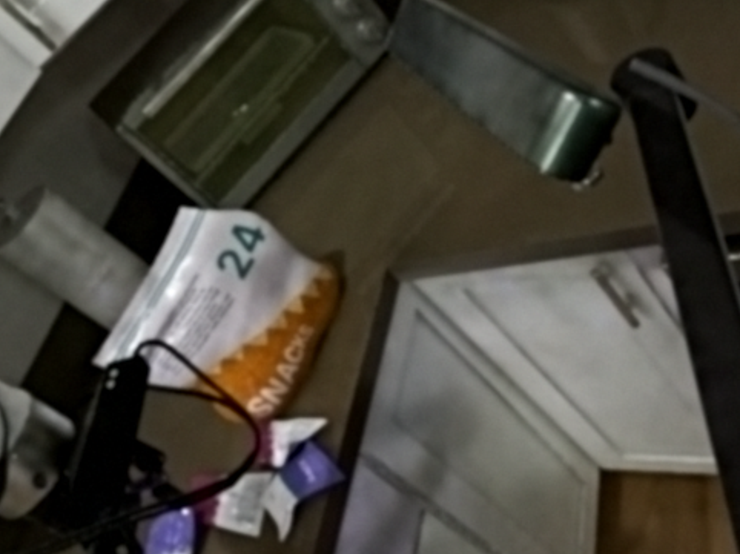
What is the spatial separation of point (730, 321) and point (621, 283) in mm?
673

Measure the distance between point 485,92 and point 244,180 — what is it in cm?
99.7

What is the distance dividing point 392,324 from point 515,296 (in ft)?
0.596

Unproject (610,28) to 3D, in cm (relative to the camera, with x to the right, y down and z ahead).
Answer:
(33.2, -34.7, 104.2)

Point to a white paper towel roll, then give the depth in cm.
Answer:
[86,260], 114.0 cm

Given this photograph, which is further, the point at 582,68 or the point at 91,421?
the point at 582,68

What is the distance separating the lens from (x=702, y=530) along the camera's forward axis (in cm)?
152.9

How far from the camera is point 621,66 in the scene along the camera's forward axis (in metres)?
0.435

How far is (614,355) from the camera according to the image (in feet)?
3.815

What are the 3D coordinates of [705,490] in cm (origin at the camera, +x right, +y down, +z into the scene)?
(64.5, 41.0, 156.4)

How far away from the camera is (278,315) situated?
958 millimetres

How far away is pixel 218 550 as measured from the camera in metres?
0.913

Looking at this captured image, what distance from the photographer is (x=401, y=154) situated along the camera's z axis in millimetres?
1153

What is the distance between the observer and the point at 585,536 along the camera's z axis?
1464mm

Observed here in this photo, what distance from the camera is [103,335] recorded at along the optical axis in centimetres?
132.4

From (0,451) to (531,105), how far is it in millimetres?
415

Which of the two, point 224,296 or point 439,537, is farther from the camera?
point 439,537

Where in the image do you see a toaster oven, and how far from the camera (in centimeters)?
[243, 71], 119.8 centimeters
